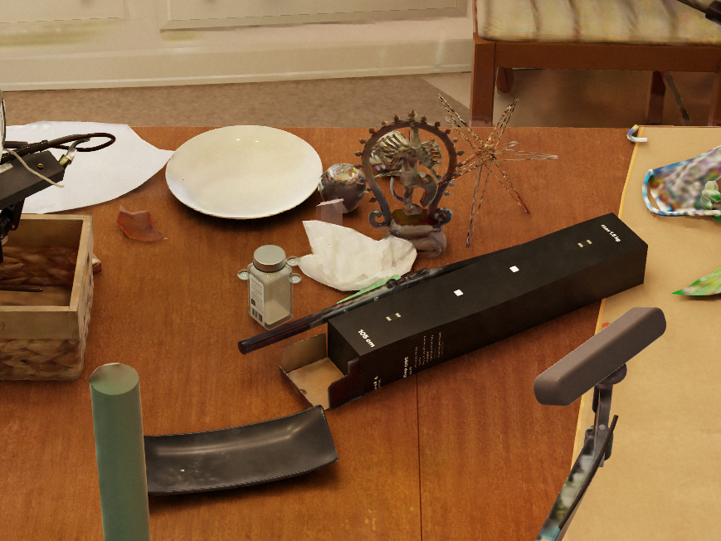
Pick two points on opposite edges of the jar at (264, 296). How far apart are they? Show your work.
Real size: about 5.9 cm
Edge pixels: (248, 296), (292, 296)
Size in pixels = 292 - 248 = 44 px
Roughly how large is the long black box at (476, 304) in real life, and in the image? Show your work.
Real size: about 50.8 cm
Edge pixels: (286, 382), (641, 238)
Size in pixels = sqrt((641 - 286)^2 + (382 - 238)^2) = 383 px
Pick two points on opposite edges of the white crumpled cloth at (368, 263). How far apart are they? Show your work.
Real size: about 13.3 cm
Edge pixels: (312, 252), (409, 271)
Size in pixels = sqrt((409 - 312)^2 + (271 - 252)^2) = 99 px
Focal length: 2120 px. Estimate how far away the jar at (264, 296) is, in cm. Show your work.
Distance from the camera = focal length * real size / size in pixels = 2120 * 5.9 / 44 = 284.3 cm
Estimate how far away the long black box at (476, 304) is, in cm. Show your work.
Distance from the camera = focal length * real size / size in pixels = 2120 * 50.8 / 383 = 281.2 cm
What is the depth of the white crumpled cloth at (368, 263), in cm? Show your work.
Distance from the camera = focal length * real size / size in pixels = 2120 * 13.3 / 99 = 284.8 cm
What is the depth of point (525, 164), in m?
3.02
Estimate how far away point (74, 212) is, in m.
2.95
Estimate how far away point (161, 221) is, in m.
2.93
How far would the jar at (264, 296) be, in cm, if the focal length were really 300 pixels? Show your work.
Distance from the camera = focal length * real size / size in pixels = 300 * 5.9 / 44 = 40.2 cm
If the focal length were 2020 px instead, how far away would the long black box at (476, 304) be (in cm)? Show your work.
Distance from the camera = focal length * real size / size in pixels = 2020 * 50.8 / 383 = 267.9 cm
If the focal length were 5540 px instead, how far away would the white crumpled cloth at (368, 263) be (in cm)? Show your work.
Distance from the camera = focal length * real size / size in pixels = 5540 * 13.3 / 99 = 744.3 cm
